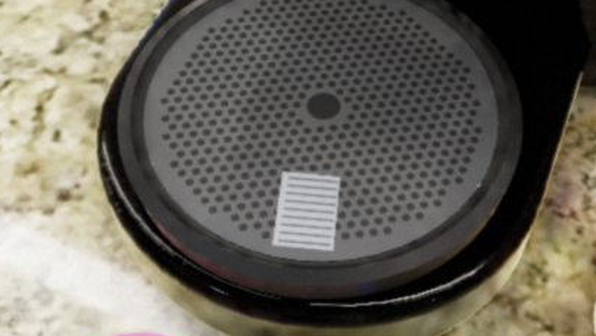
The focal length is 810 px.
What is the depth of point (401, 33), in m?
0.264
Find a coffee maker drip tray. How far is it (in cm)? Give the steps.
Position in the image: (386, 179)
Opposite edges: (117, 132), (522, 132)
Size in pixels = 522 − 117 = 405 px
Real size ≈ 11.9 cm
Depth = focal length × real size / size in pixels = 810 × 11.9 / 405 = 23.8 cm
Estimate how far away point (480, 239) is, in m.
0.236
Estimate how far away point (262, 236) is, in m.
0.221
